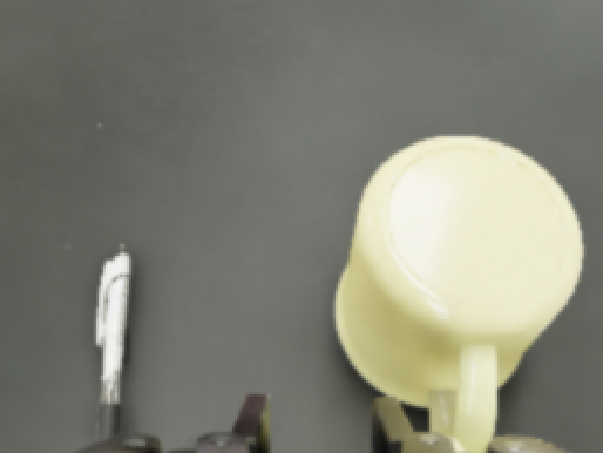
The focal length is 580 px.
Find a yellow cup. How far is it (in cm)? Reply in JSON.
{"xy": [442, 245], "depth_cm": 19.6}
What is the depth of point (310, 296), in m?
0.28
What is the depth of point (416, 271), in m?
0.19
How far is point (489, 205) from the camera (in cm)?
20.4
